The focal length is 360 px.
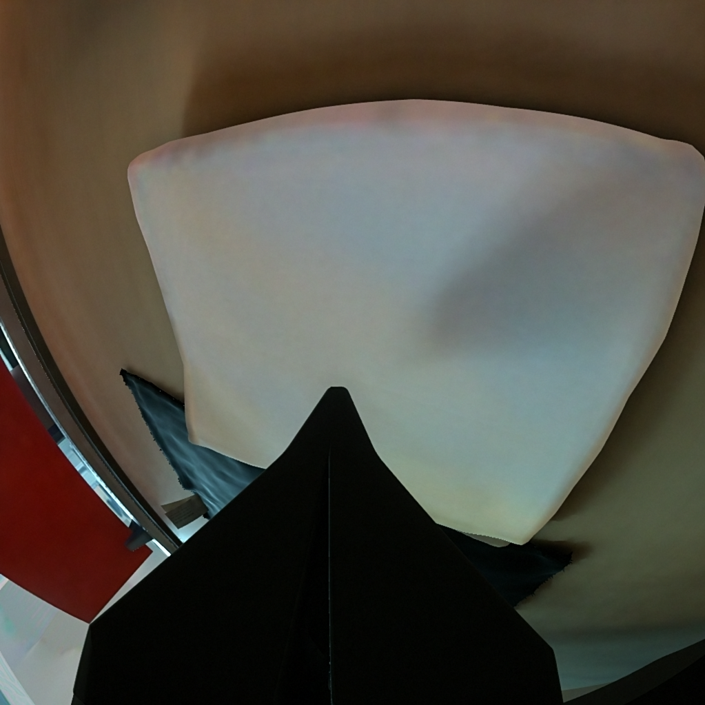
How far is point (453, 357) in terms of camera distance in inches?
3.30

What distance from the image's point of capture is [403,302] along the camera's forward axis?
82 millimetres

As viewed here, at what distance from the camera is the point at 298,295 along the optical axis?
9.4cm

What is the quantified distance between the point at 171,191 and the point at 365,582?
4.25 inches

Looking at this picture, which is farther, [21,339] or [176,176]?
[21,339]

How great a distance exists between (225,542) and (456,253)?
0.065 m

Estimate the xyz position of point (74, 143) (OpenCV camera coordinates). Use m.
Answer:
(-0.151, -0.114, 0.128)

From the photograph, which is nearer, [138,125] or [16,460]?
[138,125]

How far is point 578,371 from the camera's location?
68mm

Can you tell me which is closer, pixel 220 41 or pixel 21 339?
pixel 220 41

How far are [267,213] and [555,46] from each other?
7.8 cm

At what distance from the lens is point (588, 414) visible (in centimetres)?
7.2

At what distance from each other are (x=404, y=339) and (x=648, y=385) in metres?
0.071

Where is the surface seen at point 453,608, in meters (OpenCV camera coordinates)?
(0.009, 0.024, 0.026)

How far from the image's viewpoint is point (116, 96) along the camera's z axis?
10.0 centimetres

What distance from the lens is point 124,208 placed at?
13.5cm

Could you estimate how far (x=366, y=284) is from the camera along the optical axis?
0.083 metres
